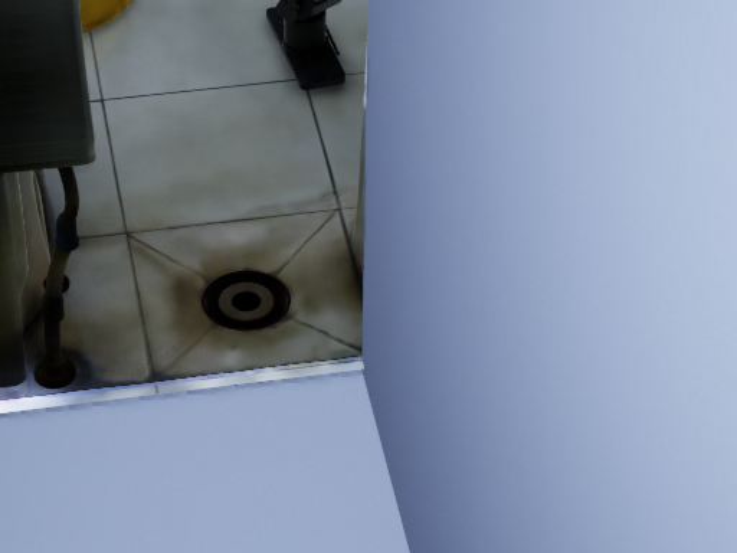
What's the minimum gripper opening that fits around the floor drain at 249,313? around 0.4 feet
